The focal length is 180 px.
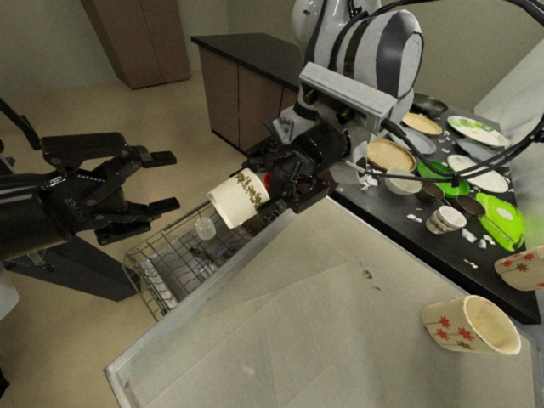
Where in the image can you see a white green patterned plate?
(459,124)

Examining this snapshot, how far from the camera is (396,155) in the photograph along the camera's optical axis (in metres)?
0.750

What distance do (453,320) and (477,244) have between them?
1.180 feet

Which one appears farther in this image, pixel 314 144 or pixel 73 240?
pixel 73 240

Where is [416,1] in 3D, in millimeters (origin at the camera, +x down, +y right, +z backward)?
(-248, 176, -217)

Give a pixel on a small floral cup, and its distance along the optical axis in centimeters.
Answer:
(243, 201), 23.2 centimeters

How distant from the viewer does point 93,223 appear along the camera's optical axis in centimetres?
20.9

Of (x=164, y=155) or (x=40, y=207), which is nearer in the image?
(x=40, y=207)

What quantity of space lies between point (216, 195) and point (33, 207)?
15.4 cm

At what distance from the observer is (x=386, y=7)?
23.6cm

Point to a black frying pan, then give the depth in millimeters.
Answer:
(434,104), 1130 millimeters

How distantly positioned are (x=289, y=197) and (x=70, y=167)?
22.6 centimetres

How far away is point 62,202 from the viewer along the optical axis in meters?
0.175

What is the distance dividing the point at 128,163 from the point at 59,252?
2.291 ft

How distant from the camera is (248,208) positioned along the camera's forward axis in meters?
0.238

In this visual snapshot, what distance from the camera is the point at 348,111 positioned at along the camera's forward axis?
21.0 centimetres

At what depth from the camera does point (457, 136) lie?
95.1 cm

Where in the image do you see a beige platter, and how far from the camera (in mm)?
[431, 126], 981 mm

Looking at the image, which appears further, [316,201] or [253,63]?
[253,63]

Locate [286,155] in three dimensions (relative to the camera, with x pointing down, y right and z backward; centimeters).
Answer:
(-7.4, 2.2, -27.4)

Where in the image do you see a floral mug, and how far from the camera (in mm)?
(460,332), 305 mm

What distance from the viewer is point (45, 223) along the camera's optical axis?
15.8cm
